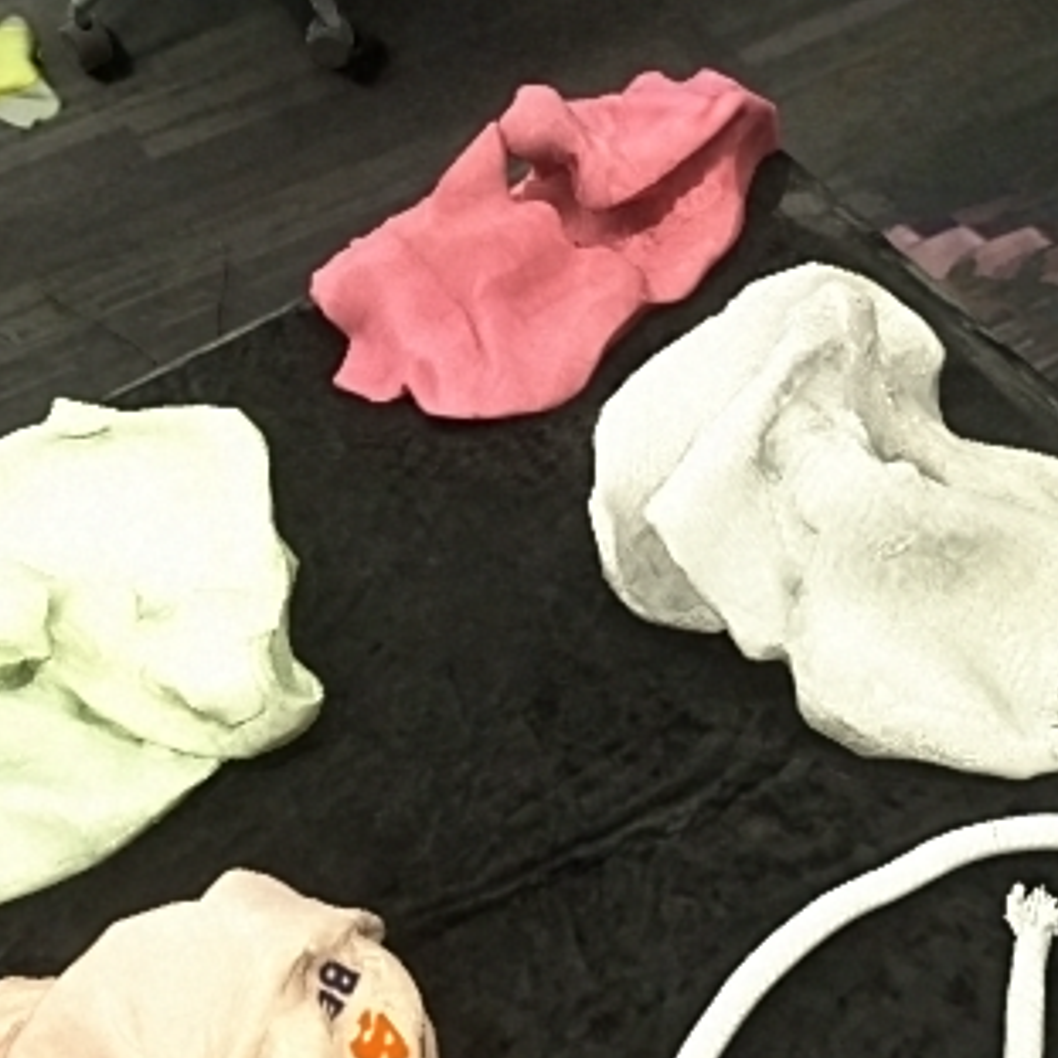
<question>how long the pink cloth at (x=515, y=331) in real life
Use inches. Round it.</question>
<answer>That's around 9 in.</answer>
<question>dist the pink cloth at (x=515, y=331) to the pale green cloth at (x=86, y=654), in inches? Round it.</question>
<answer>Estimated: 10 in.</answer>
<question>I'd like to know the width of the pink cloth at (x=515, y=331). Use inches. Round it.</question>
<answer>Close to 4 in.</answer>
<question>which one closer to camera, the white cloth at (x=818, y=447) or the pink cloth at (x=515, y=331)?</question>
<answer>The white cloth is nearer.</answer>
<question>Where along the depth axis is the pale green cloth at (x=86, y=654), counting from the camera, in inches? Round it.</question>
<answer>28 in, roughly.</answer>
